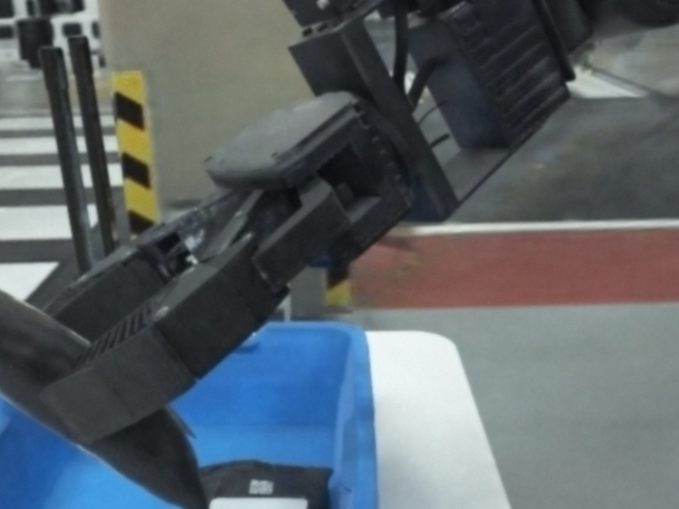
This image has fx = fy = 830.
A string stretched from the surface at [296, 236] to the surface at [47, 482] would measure 13.4 inches.
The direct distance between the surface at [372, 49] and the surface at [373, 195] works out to 2.4 inches.
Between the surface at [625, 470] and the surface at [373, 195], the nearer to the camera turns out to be the surface at [373, 195].
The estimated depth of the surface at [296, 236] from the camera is 11.5 inches.
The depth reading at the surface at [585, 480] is 72.6 inches.
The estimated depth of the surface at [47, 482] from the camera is 21.1 inches.
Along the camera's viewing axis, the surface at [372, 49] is 13.5 inches out.
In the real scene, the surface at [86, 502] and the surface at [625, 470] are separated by 63.4 inches, point to point.
